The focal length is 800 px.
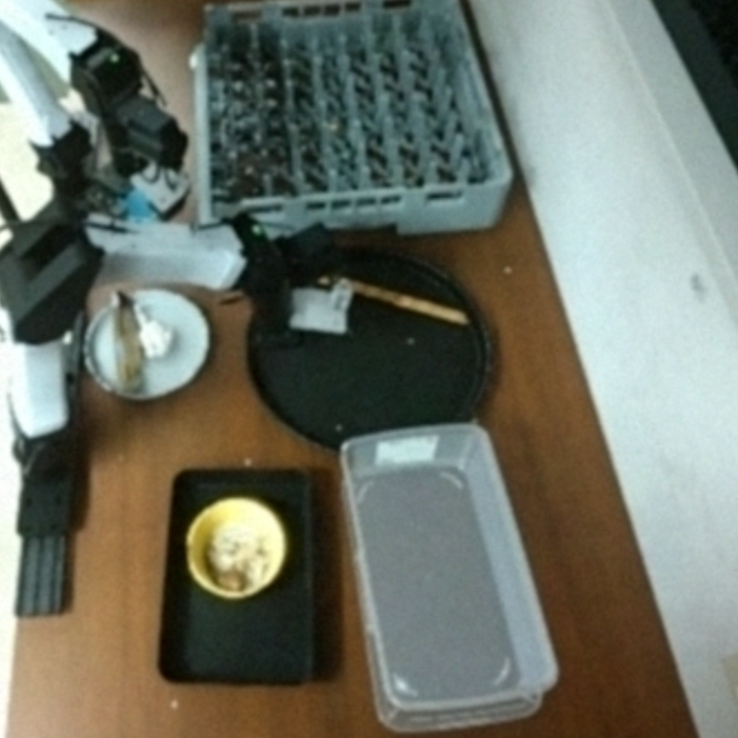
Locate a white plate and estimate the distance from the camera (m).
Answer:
(101, 338), 1.182 m

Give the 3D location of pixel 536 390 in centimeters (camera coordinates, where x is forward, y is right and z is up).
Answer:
(120.2, 23.3, -2.8)

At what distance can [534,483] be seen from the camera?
3.716ft

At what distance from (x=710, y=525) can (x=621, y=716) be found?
25.7cm

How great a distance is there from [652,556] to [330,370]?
0.481 metres

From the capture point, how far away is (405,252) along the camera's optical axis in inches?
50.23

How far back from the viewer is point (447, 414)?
45.93 inches

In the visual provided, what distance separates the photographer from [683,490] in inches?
38.49

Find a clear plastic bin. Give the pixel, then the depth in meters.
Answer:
[474, 570], 1.060 meters

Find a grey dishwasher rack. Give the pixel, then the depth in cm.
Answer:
(318,32), 150.4 cm

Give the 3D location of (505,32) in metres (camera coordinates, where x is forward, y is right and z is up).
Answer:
(1.429, 0.234, 0.597)

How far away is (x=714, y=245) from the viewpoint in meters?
0.865

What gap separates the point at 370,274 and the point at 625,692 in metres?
0.659

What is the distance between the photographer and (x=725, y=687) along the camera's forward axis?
93.3 cm

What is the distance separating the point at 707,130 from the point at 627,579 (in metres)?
0.551

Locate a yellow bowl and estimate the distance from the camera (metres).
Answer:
(216, 516), 1.039 metres

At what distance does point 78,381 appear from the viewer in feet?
3.748

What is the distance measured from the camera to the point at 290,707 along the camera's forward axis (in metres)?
0.969
